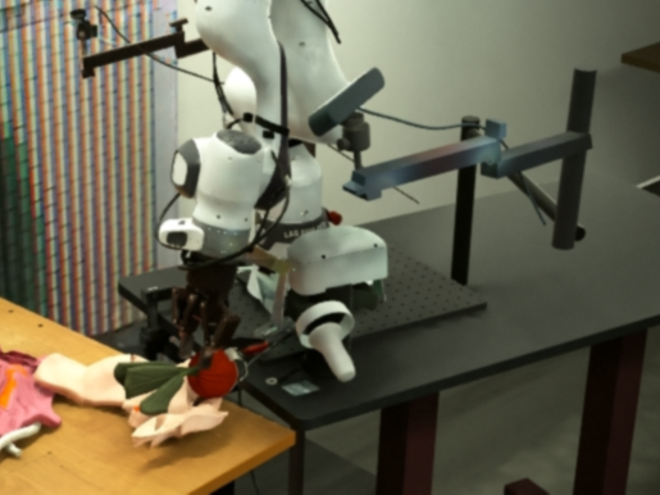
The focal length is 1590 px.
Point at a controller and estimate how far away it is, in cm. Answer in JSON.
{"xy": [324, 337], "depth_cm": 246.0}
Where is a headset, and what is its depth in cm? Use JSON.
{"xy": [306, 271], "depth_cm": 247.0}
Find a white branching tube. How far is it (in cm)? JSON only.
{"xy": [26, 432], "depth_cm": 235.4}
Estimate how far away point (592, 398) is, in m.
3.304
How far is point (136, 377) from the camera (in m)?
2.356
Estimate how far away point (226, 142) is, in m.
2.286
